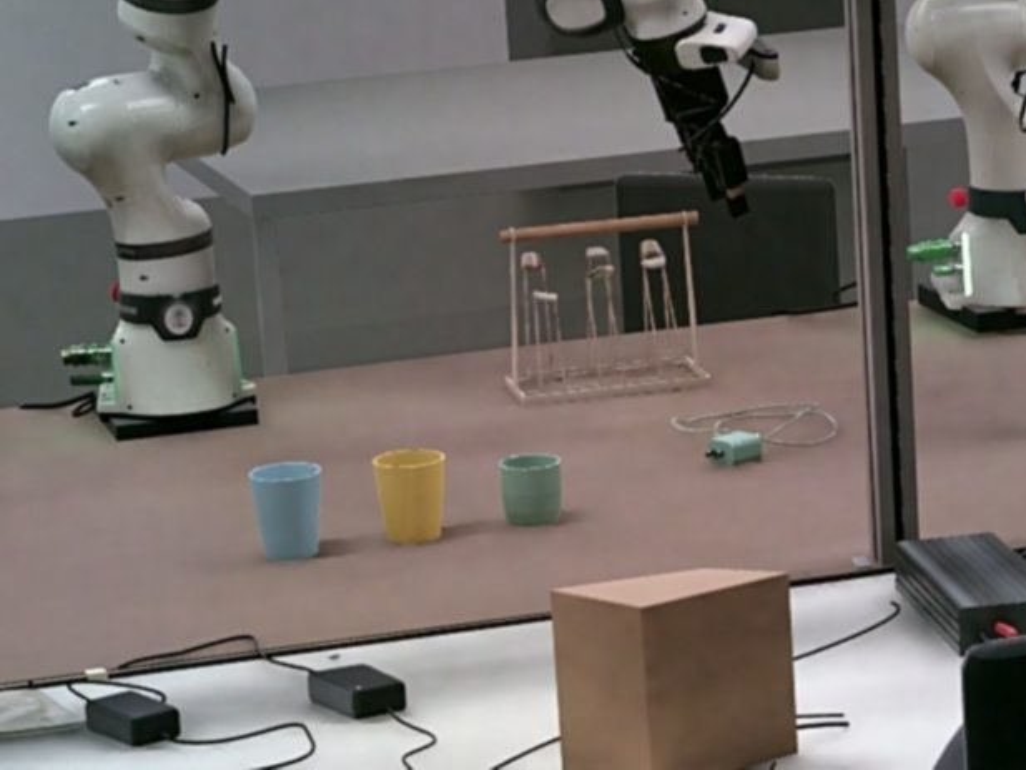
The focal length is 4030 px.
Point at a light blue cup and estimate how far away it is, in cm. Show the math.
Position in the image: (278, 504)
Endpoints: (256, 511), (320, 511)
Apparent size = 320 - 256 = 64 px
Physical size ≈ 6.5 cm
Depth = focal length · physical size / apparent size = 4030 · 6.5 / 64 = 409.3 cm
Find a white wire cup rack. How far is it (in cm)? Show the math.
Position in the image: (529, 265)
Endpoints: (594, 221), (611, 395)
Apparent size = √((611 - 594)² + (395 - 221)²) = 175 px
Physical size ≈ 20.6 cm
Depth = focal length · physical size / apparent size = 4030 · 20.6 / 175 = 474.4 cm
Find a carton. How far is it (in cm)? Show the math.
Position in the image: (699, 664)
Endpoints: (555, 678), (792, 665)
Apparent size = √((792 - 555)² + (678 - 665)²) = 237 px
Physical size ≈ 19.7 cm
Depth = focal length · physical size / apparent size = 4030 · 19.7 / 237 = 335.0 cm
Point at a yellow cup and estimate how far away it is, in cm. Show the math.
Position in the image: (411, 523)
Endpoints: (379, 497), (441, 497)
Apparent size = 441 - 379 = 62 px
Physical size ≈ 6.4 cm
Depth = focal length · physical size / apparent size = 4030 · 6.4 / 62 = 416.0 cm
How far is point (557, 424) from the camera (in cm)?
458.3
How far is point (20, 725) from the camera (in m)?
3.552
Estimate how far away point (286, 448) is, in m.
4.551
